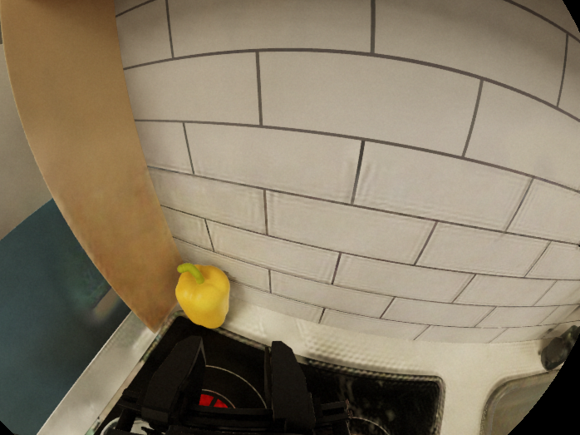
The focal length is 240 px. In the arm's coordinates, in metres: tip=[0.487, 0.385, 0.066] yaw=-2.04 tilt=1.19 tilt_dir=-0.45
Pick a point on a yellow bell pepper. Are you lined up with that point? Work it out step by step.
Yellow bell pepper: pixel (210, 289)
Spot straight below the gripper: (249, 380)
Error right in the picture ≈ -0.028 m
Error up in the picture ≈ 0.063 m
Picture right, in the arm's axes = (cos(yaw), sin(yaw)) = (cos(-2.04), sin(-2.04)) = (-0.452, -0.892)
Picture up, in the arm's axes = (-sin(yaw), cos(yaw)) = (0.892, -0.452)
Move = error right × picture right + error up × picture up = -0.028 × (-0.452, -0.892) + 0.063 × (0.892, -0.452) = (0.069, -0.003) m
Target = tip + move = (0.487, 0.385) + (0.069, -0.003) = (0.556, 0.382) m
Distance to move = √(0.069² + (-0.003)²) = 0.069 m
Lined up (within 0.02 m)? 0.069 ≥ 0.02, so no
